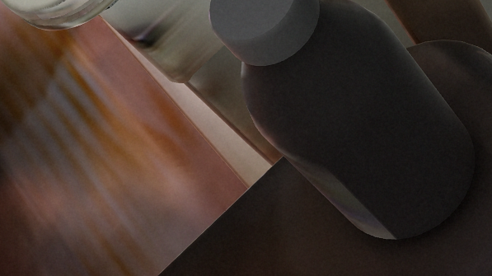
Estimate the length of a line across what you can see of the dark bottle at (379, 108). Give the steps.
Real size: about 6.0 cm
Edges: (303, 175), (422, 71)
Size in pixels = sqrt((422 - 303)^2 + (175 - 71)^2) = 158 px
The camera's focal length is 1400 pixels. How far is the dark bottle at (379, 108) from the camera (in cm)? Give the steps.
Distance = focal length * real size / size in pixels = 1400 * 6.0 / 158 = 53.2 cm
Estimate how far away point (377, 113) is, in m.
0.500
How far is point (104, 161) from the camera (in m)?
1.243
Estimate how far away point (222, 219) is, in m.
0.619
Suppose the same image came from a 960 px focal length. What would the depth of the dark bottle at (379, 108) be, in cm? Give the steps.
Distance = focal length * real size / size in pixels = 960 * 6.0 / 158 = 36.5 cm
